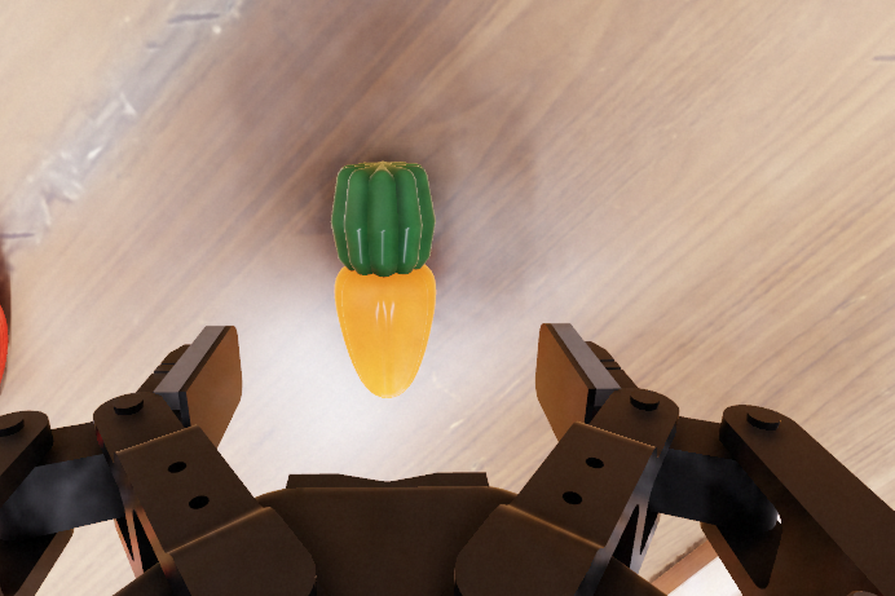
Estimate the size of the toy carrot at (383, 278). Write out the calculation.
Actual size ≈ 9.1 cm
Edges: (383, 161), (383, 398)
Apparent size = 398 − 161 = 237 px
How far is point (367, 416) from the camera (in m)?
0.256
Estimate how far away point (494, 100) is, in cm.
21.5
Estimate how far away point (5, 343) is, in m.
0.240
